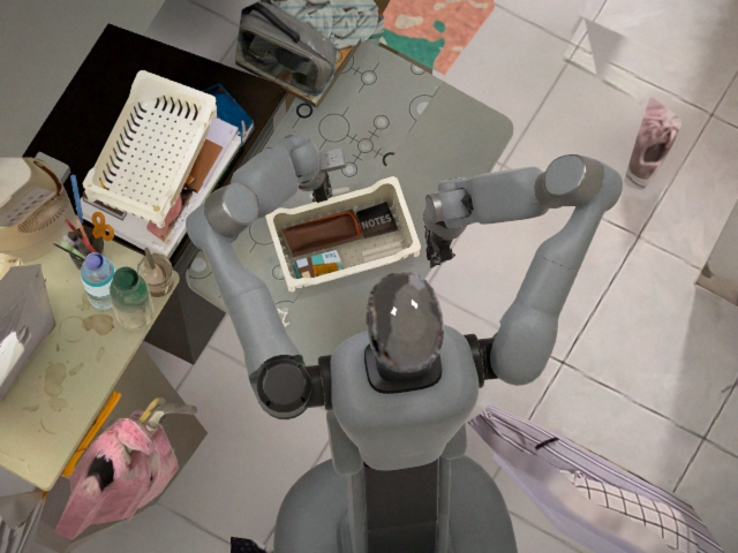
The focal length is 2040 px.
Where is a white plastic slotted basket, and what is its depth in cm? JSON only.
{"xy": [385, 191], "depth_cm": 450.4}
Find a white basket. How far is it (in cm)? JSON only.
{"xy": [159, 165], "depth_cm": 441.6}
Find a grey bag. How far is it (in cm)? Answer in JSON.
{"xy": [273, 25], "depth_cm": 467.7}
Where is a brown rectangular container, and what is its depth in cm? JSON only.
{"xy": [337, 232], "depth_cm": 448.1}
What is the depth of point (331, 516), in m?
4.73
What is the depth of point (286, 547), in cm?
471.8
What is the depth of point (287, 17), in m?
4.68
